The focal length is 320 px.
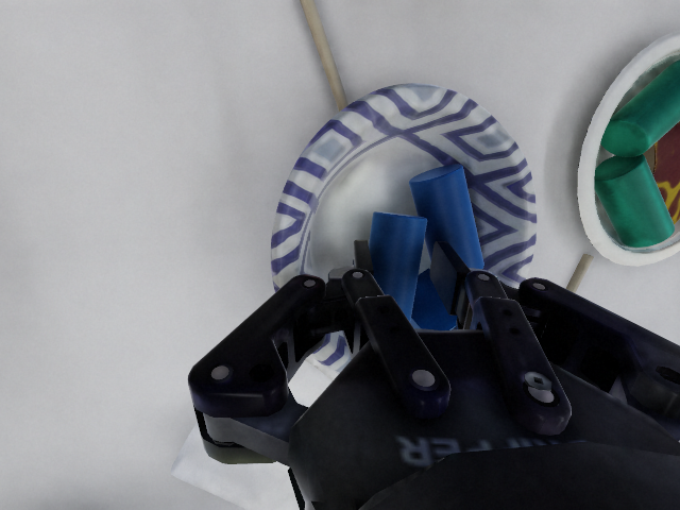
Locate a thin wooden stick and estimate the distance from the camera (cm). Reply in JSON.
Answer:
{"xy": [318, 32], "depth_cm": 15.3}

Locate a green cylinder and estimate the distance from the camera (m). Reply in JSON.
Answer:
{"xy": [641, 217], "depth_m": 0.204}

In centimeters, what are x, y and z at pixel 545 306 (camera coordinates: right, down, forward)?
(7.2, 1.8, 11.1)

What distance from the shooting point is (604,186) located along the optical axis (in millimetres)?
204

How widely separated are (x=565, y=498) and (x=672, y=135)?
0.944 feet

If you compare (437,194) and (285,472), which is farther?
(285,472)

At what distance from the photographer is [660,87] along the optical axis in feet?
0.616

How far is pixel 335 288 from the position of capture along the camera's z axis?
0.406 feet

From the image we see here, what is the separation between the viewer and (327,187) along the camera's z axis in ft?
0.521

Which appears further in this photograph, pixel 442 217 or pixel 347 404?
pixel 442 217

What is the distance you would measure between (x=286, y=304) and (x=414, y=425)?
2.11 inches

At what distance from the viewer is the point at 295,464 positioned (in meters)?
0.063

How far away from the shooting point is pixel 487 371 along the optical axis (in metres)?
0.080

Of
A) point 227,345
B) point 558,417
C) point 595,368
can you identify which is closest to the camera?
point 558,417

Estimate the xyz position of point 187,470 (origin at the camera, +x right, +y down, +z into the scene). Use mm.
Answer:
(-80, 114, 168)

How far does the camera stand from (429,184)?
6.34 inches

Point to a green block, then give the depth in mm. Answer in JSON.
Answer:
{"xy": [649, 124], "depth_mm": 182}

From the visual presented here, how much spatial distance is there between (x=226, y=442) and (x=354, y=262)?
85mm

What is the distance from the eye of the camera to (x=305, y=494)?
0.058 meters

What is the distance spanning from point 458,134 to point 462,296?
0.085m
